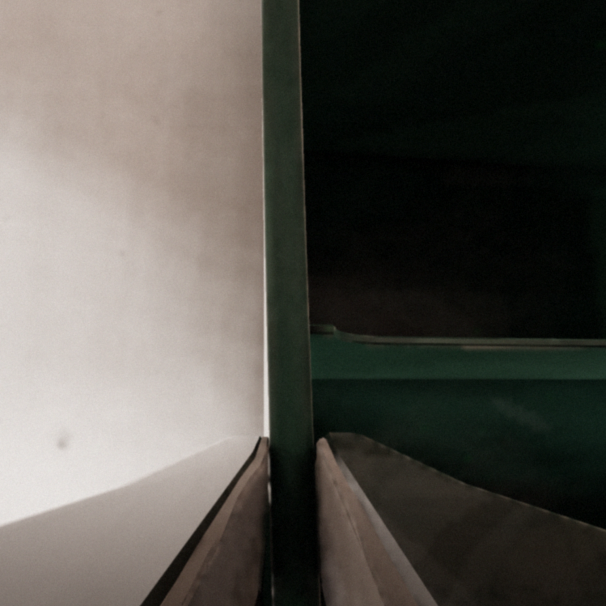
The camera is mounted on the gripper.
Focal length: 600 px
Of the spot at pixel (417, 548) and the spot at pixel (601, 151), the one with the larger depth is the spot at pixel (601, 151).
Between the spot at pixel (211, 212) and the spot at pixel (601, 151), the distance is 10.0 centimeters.
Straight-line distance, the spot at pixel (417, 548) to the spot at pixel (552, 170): 16.0 centimeters.
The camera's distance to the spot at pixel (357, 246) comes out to 14.9 centimeters.
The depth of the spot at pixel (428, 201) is 15.5 centimeters.
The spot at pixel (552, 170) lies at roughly 16.3 centimeters from the camera.
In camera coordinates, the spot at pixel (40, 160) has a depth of 13.9 centimeters.
